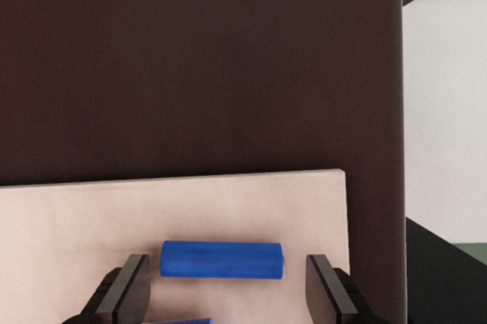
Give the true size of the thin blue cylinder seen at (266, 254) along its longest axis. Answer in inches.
Roughly 1.9 in

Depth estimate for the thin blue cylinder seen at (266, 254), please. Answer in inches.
Roughly 5.2 in

